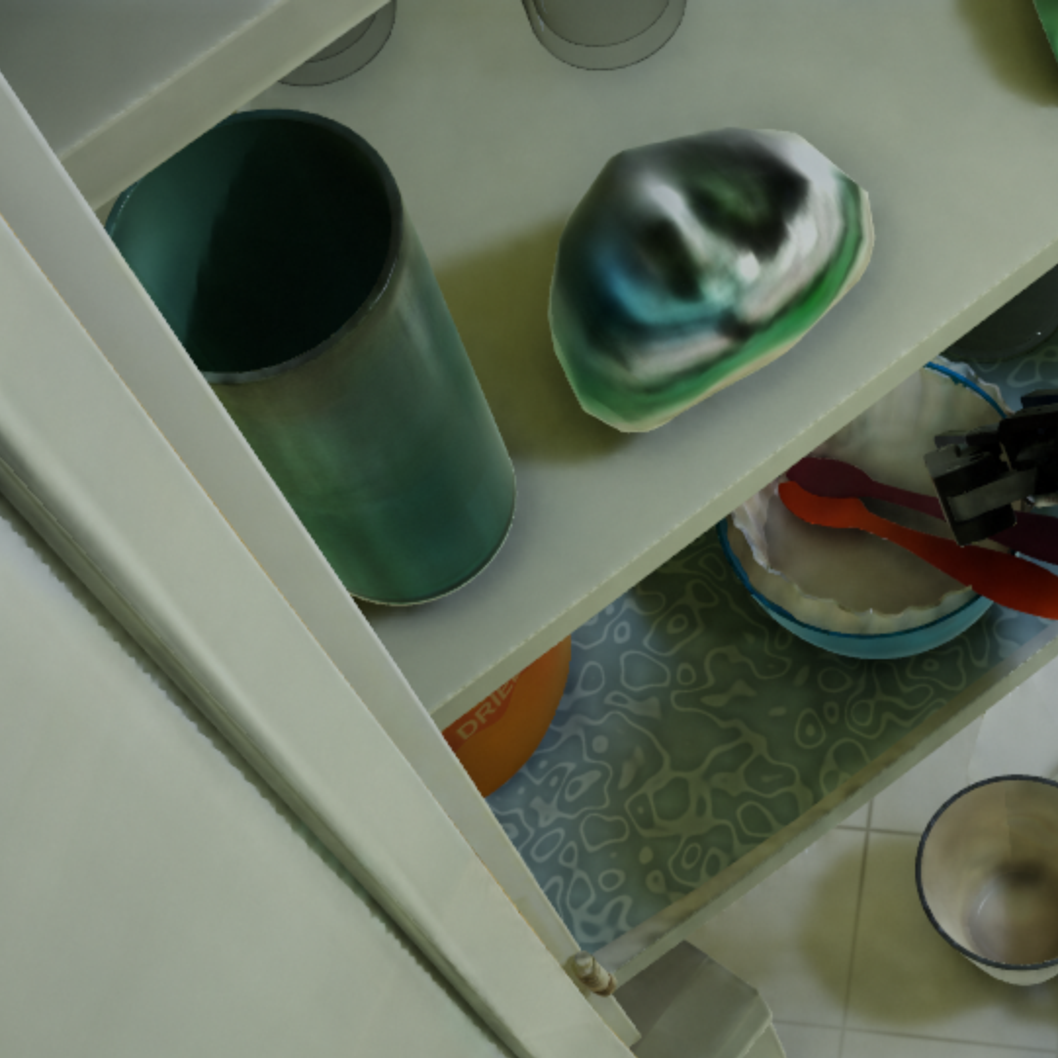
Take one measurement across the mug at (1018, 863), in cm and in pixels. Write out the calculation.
Physical size ≈ 10.1 cm
Edges: (1018, 774), (1018, 983)
Size in the image = 983 − 774 = 209 px
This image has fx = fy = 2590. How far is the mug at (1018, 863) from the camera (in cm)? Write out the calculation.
Distance = focal length × physical size ÷ size in the image = 2590 × 10.1 ÷ 209 = 125.2 cm
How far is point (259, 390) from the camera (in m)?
0.59
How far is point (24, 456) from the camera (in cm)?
41.8
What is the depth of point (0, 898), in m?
0.46
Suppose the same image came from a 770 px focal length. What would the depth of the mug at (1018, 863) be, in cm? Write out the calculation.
Distance = focal length × physical size ÷ size in the image = 770 × 10.1 ÷ 209 = 37.2 cm
